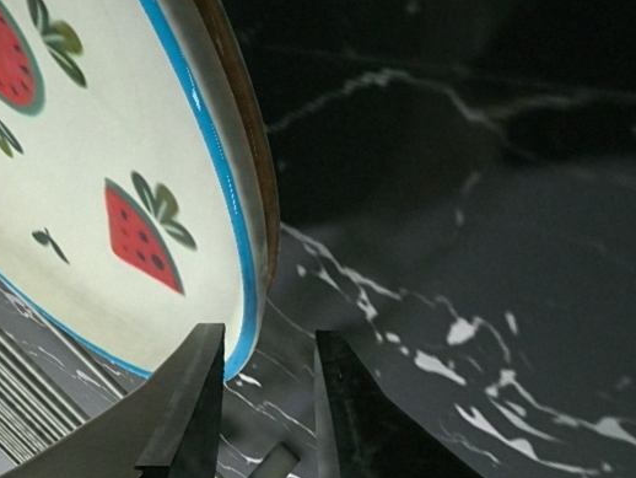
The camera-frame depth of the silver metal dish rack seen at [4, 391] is 39.6 cm.
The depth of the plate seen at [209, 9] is 11.9 cm.
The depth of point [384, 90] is 14.3 cm.
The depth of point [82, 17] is 15.2 cm.
